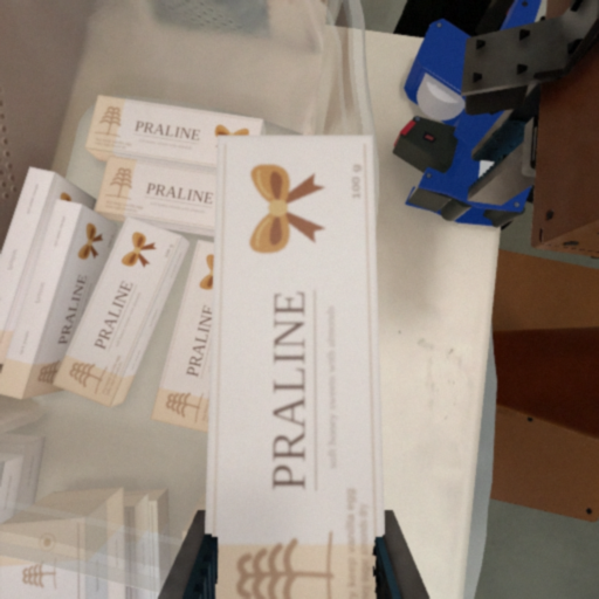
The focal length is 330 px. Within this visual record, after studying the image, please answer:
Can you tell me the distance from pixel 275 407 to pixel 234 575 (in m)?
0.047

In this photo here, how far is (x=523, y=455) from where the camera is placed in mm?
736

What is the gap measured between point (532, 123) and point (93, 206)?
13.23 inches

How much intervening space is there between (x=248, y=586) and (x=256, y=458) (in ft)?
0.113

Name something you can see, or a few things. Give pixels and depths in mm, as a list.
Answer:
- flat box (130, 294): 277 mm
- white box (309, 435): 99 mm

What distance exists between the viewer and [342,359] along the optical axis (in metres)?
0.102

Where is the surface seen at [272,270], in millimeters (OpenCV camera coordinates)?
(-9, -9, 105)

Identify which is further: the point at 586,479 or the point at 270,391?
the point at 586,479

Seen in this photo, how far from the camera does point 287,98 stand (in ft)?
0.950

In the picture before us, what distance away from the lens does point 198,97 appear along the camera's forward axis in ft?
1.035

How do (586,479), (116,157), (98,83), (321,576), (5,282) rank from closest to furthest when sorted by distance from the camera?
(321,576) < (5,282) < (116,157) < (98,83) < (586,479)

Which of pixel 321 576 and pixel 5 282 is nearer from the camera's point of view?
pixel 321 576

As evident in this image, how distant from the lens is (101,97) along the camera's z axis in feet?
0.979

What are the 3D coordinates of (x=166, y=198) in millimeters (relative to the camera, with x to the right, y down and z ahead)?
(-115, -87, 287)

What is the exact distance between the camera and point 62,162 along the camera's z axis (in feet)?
1.017

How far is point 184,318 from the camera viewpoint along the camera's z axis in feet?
0.900

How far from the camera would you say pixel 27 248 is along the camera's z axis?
0.252 m

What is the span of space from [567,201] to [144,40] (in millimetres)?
320
